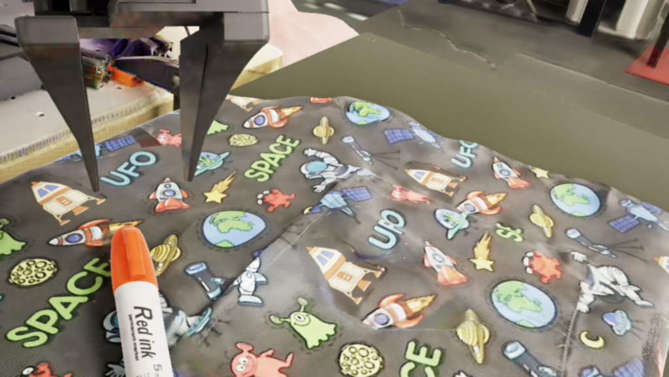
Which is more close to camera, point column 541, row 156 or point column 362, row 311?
point column 362, row 311
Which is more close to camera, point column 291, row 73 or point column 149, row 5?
point column 149, row 5
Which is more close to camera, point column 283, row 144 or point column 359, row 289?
point column 359, row 289
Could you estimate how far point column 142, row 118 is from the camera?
56.3 cm
